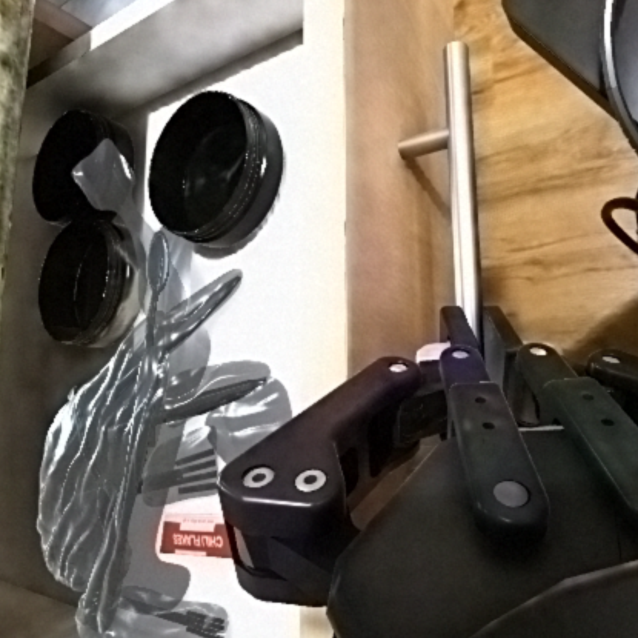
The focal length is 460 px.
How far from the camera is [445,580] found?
65mm

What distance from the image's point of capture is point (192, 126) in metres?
0.333

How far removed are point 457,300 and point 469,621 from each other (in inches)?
4.71

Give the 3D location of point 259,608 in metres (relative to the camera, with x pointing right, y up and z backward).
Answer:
(-0.027, -0.160, -0.268)

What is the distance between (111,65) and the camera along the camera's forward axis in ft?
1.170

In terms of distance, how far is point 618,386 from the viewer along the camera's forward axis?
105 millimetres

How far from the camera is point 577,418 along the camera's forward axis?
0.085 meters

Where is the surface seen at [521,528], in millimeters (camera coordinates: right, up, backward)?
(32, -32, -64)

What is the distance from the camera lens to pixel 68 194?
0.449 m

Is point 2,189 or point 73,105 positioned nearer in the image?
point 2,189

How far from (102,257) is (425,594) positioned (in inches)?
15.43

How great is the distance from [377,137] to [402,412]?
0.111 metres

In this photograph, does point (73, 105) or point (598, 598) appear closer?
point (598, 598)

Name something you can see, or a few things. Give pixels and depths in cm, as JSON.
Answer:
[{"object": "clear plastic bag", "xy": [134, 437], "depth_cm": 31.1}, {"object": "black lid", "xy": [229, 180], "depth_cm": 31.9}, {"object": "wrapped cutlery", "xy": [145, 623], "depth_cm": 29.9}]

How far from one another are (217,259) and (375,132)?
174 mm

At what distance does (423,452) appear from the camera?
6.61 inches

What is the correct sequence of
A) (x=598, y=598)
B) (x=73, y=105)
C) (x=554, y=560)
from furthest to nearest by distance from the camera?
(x=73, y=105), (x=554, y=560), (x=598, y=598)

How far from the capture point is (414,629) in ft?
0.197
